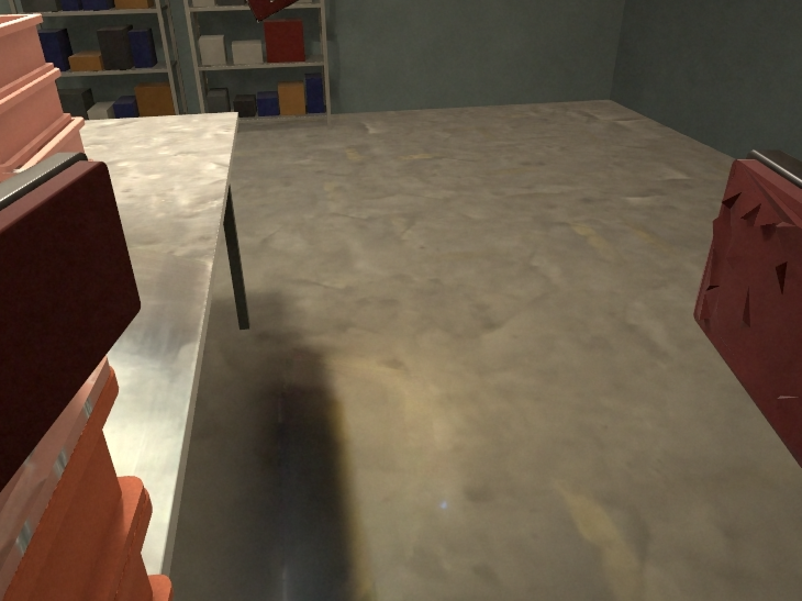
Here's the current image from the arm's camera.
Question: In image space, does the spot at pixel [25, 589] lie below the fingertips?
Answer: yes

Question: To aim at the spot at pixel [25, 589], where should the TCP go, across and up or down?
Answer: left 18.0cm, then down 23.9cm

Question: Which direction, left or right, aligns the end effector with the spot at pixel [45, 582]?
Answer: left

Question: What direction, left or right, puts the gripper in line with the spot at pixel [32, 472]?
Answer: left

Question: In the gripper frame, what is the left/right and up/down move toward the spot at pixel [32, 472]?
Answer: left 19.9cm, then down 21.6cm

